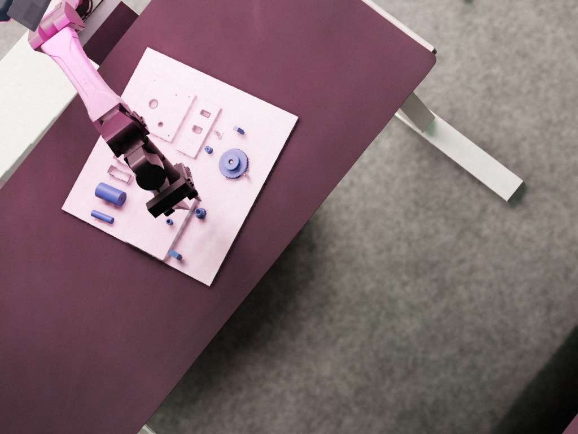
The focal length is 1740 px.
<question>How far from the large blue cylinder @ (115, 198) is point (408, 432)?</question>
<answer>104 centimetres.</answer>
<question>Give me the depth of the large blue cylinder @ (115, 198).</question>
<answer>356 centimetres.</answer>
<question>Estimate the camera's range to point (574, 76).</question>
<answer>424 centimetres.</answer>
